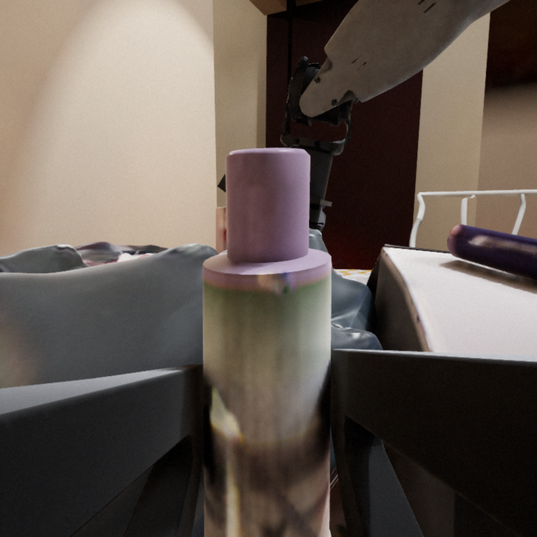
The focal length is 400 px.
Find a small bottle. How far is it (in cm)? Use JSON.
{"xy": [279, 413], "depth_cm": 6.3}
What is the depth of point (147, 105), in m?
1.379
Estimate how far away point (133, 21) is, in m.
1.300
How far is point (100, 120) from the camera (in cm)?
120.8
